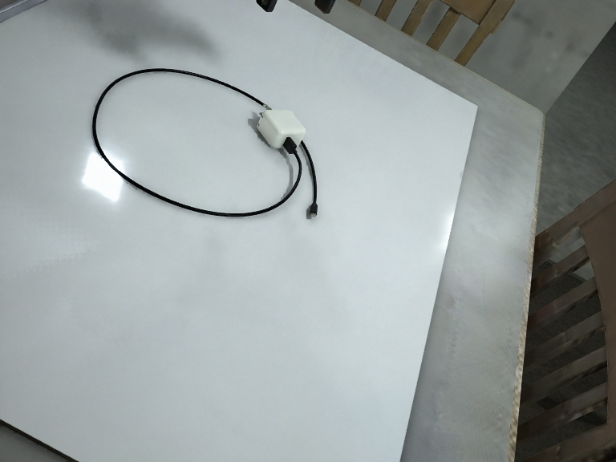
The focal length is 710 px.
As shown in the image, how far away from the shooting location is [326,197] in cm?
83.3

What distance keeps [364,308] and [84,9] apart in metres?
0.531

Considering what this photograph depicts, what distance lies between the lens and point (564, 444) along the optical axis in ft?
2.396

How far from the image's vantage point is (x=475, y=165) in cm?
105.3

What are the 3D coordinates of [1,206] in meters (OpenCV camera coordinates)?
(-0.268, -0.021, 0.621)

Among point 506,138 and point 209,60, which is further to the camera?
point 506,138

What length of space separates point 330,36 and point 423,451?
743mm

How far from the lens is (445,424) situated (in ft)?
2.162

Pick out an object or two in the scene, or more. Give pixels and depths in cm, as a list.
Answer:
- black cable (289,196): 79.0 cm
- white charger (274,127): 84.6 cm

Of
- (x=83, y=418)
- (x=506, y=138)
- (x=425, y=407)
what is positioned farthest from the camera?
(x=506, y=138)

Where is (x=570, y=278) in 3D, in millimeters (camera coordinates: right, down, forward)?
(897, 163, 2425)

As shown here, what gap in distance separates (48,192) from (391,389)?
36.5cm

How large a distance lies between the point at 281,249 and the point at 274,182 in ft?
0.359

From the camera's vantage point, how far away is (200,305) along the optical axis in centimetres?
63.4

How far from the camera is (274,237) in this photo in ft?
2.437

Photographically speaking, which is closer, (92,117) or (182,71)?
(92,117)

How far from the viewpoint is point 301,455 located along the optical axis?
1.851 ft

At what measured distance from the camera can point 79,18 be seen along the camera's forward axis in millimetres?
885
